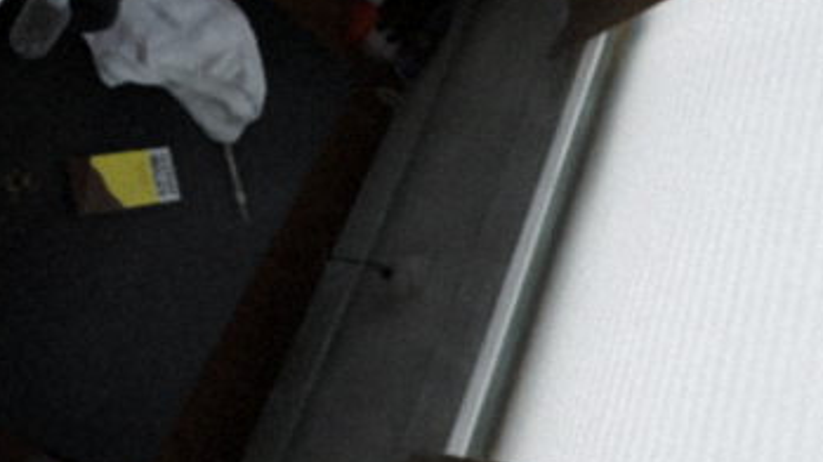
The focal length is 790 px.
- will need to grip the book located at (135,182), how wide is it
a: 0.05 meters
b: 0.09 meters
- b
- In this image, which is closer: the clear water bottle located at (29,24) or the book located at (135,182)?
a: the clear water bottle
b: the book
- a
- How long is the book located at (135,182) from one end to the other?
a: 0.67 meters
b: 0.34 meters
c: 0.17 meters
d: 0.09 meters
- c
